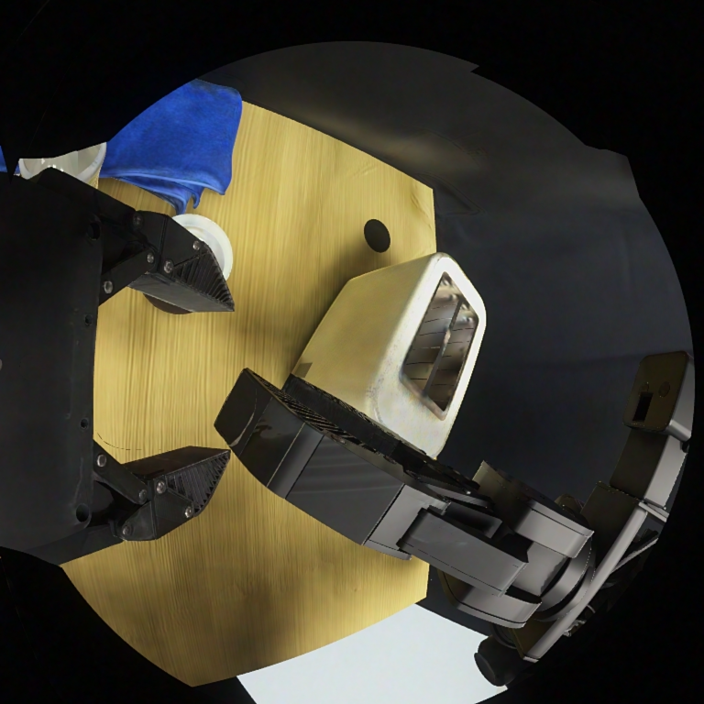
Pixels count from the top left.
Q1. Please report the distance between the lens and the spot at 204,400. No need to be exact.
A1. Roughly 38 cm from the viewpoint.

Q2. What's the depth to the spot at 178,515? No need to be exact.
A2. Estimated at 12 cm.

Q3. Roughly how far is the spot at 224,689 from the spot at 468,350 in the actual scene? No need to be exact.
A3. About 68 cm apart.

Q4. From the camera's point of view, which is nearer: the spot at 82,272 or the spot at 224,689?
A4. The spot at 82,272, by the look of it.

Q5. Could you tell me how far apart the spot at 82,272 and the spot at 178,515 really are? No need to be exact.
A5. Roughly 10 cm in a straight line.

